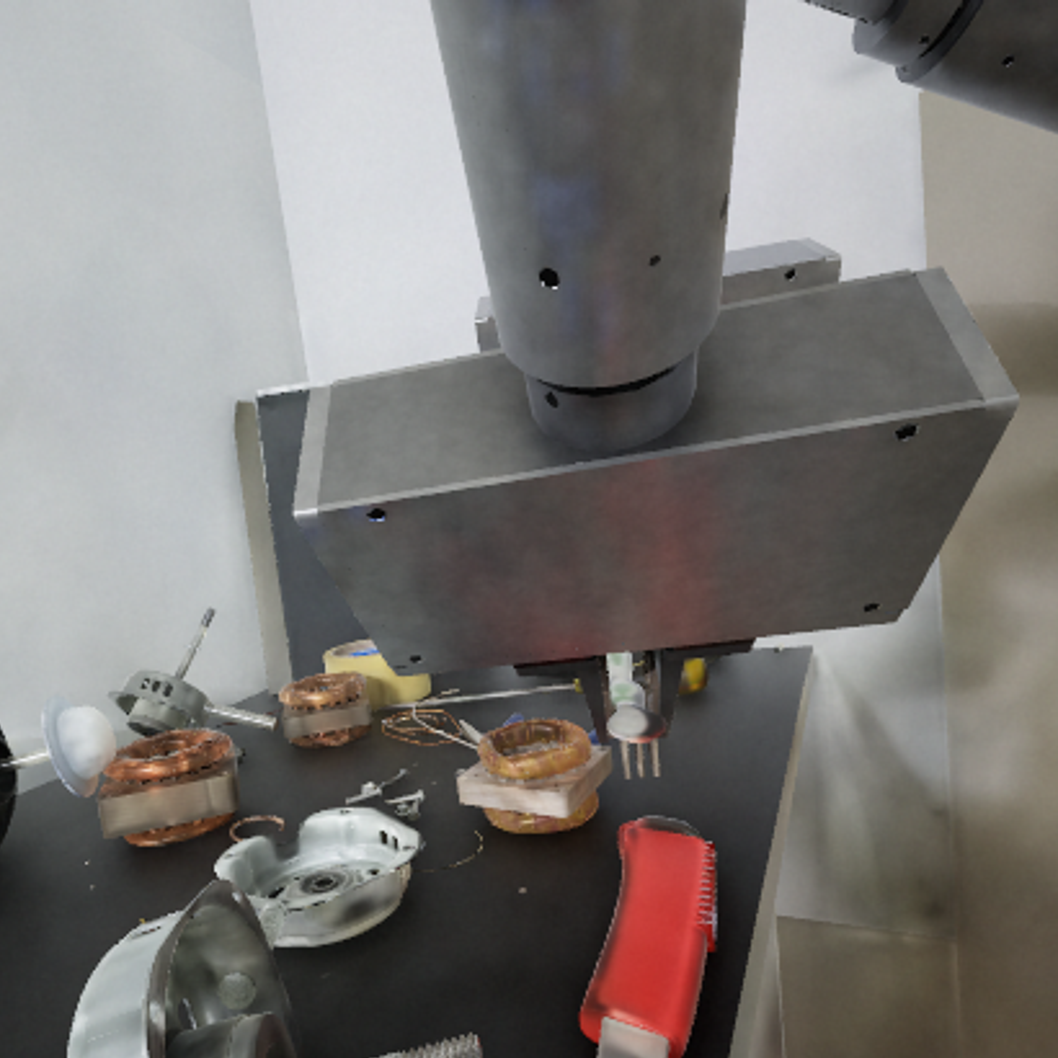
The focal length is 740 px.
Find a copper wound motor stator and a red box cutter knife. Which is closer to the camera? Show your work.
Copper wound motor stator: at (504, 778), depth ≈ 39.5 cm
Red box cutter knife: at (659, 925), depth ≈ 27.6 cm
Comparison: 27.6 < 39.5
Answer: red box cutter knife
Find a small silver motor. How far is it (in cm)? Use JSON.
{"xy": [181, 700], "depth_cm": 62.3}
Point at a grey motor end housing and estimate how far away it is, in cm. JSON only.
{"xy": [331, 901], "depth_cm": 30.6}
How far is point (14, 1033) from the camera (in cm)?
28.7
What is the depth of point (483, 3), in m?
0.093
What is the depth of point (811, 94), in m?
0.656
